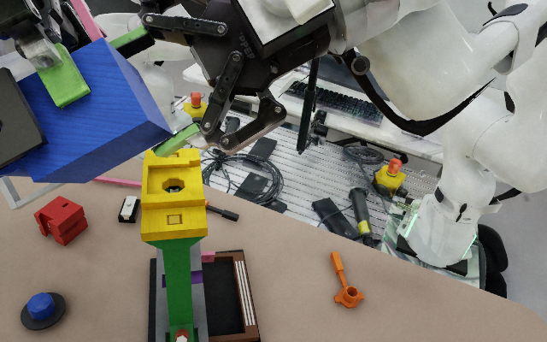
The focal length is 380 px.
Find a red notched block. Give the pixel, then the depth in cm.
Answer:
(58,213), 67.8 cm

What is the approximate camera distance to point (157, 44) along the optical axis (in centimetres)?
89.8

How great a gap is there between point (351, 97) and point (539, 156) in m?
0.795

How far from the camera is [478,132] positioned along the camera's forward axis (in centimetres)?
73.0

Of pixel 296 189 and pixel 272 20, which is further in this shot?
pixel 296 189

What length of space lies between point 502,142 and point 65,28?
0.707 meters

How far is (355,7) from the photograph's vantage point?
0.913ft

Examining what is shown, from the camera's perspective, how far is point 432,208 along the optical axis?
875 millimetres

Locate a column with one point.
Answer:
[176,263]

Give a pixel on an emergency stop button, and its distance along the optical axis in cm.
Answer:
(391, 174), 110.7 cm

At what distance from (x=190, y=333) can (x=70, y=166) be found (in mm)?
322

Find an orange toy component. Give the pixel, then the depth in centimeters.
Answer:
[350,290], 67.6 centimeters

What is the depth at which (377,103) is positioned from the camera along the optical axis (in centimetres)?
42.4

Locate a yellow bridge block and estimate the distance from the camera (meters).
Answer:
(153, 169), 0.461 meters

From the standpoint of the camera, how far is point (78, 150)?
0.255 meters

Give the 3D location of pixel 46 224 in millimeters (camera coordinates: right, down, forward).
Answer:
(-415, 98, 692)

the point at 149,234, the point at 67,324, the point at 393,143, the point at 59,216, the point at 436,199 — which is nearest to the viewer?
the point at 149,234

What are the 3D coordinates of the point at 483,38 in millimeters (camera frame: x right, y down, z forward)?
(214, -135, 385)

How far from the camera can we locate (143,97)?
0.284m

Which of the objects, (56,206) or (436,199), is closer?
(56,206)

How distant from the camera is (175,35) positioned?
30.3cm

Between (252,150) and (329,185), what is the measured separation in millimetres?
267
